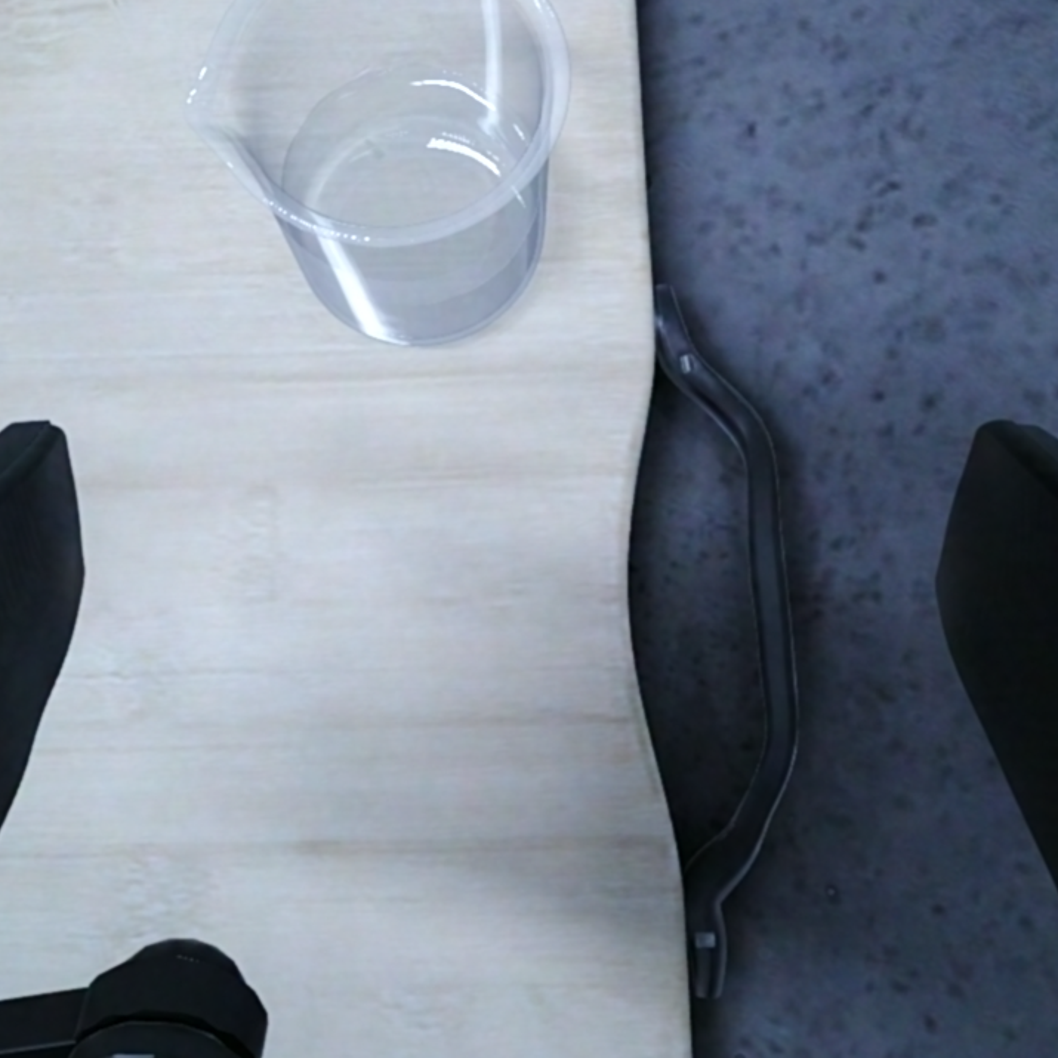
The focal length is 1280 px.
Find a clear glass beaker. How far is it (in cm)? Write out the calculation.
Pixel: (435, 234)
Endpoints: (276, 219), (555, 11)
Span in the image = √((555 − 276)² + (219 − 11)²) = 348 px
Physical span ≈ 4.7 cm
Distance = focal length × physical span ÷ span in the image = 1280 × 4.7 ÷ 348 = 17.3 cm
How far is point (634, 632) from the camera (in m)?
0.23
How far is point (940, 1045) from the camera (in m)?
0.21
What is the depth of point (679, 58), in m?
0.26
